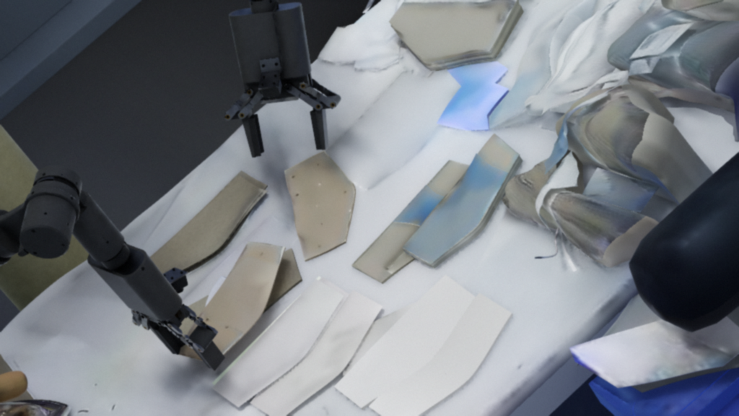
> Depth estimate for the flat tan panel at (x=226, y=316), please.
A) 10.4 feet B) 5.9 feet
A
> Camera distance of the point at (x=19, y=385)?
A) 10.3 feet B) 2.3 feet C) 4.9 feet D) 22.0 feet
A
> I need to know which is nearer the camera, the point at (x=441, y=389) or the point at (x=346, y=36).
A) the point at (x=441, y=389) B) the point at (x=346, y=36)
A
